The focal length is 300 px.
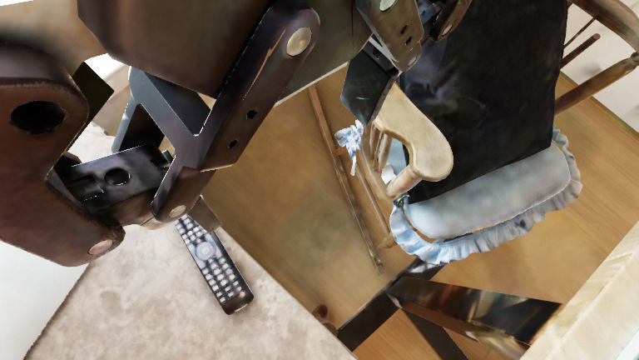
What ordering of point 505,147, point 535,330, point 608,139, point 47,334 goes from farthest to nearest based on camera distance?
point 608,139, point 505,147, point 47,334, point 535,330

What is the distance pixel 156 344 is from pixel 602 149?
166.9 centimetres

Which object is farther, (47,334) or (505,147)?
(505,147)

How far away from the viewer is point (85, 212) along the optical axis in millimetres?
61

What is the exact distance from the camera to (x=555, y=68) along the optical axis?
0.564 metres

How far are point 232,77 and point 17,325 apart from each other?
59.2 centimetres

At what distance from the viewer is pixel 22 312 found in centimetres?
42.4

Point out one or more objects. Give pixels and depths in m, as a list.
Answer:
- blue ruffled chair cushion [512, 191]: 0.641 m
- black remote control [230, 290]: 0.444 m

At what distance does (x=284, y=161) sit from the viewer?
3.569 ft

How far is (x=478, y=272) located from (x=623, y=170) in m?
0.790

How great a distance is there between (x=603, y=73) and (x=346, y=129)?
20.73 inches

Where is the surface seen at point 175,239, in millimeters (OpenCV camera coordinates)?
(-228, 95, 472)

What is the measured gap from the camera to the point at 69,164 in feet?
0.250

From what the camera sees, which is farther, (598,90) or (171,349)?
(598,90)

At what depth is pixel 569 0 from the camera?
23.06 inches

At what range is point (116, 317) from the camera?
43.9 centimetres

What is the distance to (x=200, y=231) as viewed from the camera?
454 mm

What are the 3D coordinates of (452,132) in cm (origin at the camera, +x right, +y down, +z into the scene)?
(23.2, -8.4, 52.0)
